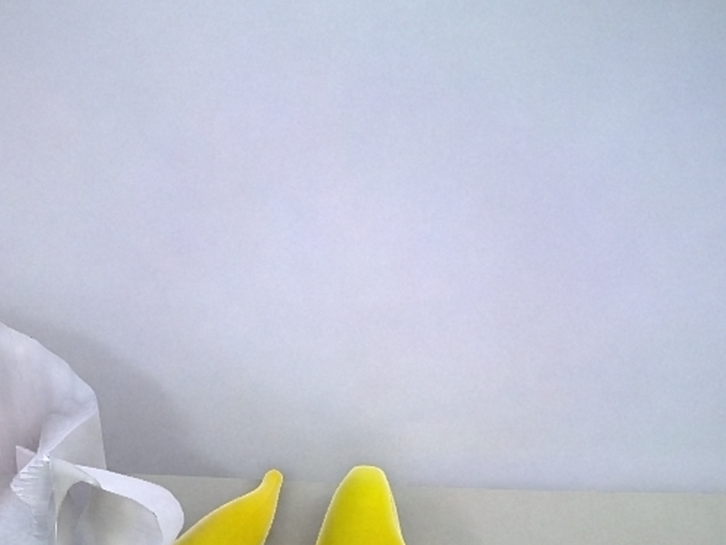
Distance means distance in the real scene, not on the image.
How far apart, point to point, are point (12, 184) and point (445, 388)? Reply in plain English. Taking depth into account, point (12, 184) and point (445, 388) are 244 millimeters apart.
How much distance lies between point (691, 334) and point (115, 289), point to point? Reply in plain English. The vector from point (691, 334) to point (115, 289) has a length of 293 millimeters.
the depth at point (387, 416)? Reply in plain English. From the lens, point (387, 416) is about 393 millimeters away.
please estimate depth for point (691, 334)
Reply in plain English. From the lens, point (691, 334) is about 365 millimeters away.
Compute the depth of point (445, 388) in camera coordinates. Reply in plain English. Relative to the camera, point (445, 388) sits at a depth of 385 millimeters.
